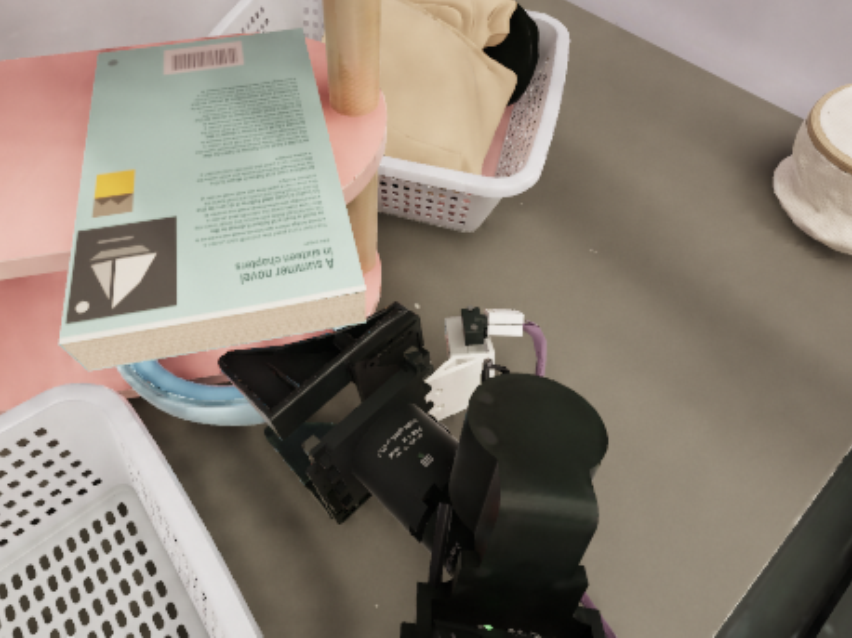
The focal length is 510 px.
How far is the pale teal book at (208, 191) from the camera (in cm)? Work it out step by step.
Actual size ≈ 12.5 cm
Opposite edges: (76, 215), (336, 169)
Size in the image = √((336 − 76)² + (215 − 169)²) = 264 px
Distance = focal length × actual size ÷ size in the image = 510 × 12.5 ÷ 264 = 24.1 cm
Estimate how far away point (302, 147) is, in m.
0.26
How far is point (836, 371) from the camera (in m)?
0.43
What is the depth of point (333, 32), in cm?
27.4
